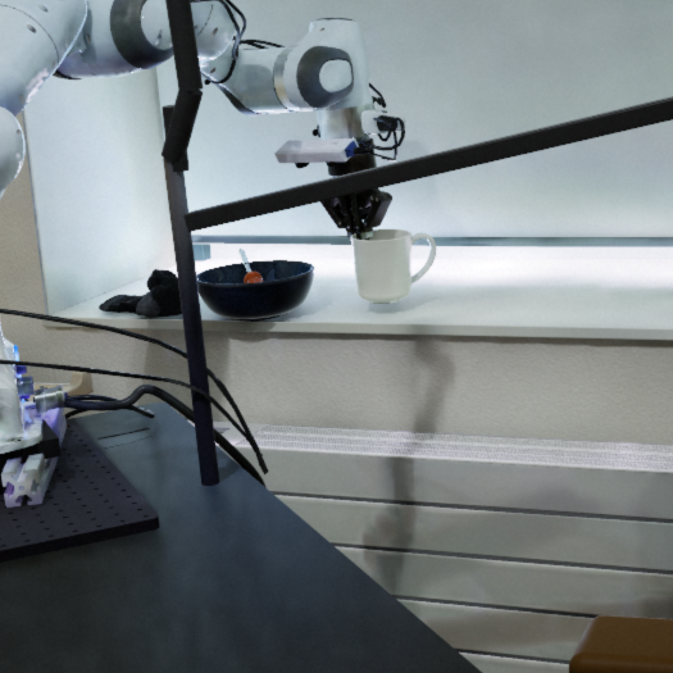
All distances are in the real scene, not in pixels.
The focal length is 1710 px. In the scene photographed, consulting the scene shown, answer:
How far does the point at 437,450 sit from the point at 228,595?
0.872 metres

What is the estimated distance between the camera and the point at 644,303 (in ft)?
8.206

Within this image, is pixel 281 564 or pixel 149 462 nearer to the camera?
pixel 281 564

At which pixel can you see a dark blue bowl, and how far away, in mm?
[263,298], 2543 mm

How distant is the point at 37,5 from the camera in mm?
2033

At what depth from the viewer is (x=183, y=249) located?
1.876 metres

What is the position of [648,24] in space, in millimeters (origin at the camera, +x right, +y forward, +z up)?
(481, 2641, 481)

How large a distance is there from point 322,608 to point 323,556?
130 millimetres

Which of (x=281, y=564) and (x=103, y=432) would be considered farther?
(x=103, y=432)

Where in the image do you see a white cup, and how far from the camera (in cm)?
(389, 268), 253.9 cm

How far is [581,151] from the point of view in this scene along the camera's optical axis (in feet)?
8.965

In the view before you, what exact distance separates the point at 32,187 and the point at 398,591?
87.3 centimetres

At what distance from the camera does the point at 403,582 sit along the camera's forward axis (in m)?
2.481

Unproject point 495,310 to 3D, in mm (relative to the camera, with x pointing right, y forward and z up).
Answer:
(235, 2533, 38)

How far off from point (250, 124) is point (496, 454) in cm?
87.0

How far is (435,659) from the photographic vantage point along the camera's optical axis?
1.433m

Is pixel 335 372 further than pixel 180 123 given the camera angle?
Yes

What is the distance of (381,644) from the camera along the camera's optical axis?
1.474m

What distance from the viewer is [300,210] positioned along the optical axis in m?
2.980
